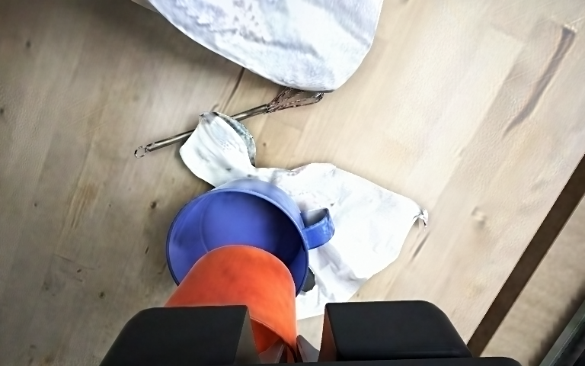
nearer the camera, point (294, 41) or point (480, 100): Point (294, 41).
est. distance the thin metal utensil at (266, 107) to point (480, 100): 180 millimetres.
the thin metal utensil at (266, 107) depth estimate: 239 millimetres.
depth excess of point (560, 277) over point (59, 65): 69 millimetres.
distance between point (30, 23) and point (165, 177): 169 millimetres.
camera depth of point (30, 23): 240 millimetres.
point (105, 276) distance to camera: 273 millimetres.
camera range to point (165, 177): 257 millimetres.
